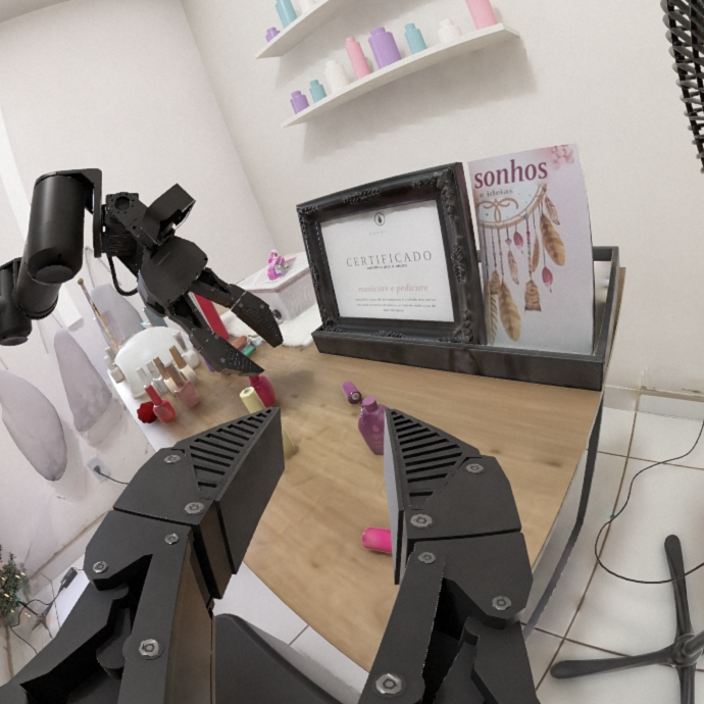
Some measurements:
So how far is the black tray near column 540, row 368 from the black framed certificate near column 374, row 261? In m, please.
About 0.235 meters.
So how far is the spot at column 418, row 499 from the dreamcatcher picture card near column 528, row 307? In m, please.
About 0.316 meters.
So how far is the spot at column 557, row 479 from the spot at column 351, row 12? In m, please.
About 1.379 meters.
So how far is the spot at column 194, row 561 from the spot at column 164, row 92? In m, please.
About 2.023 meters.
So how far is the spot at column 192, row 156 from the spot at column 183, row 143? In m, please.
About 0.087 meters.
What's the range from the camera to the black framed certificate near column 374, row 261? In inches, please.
About 17.4 inches.
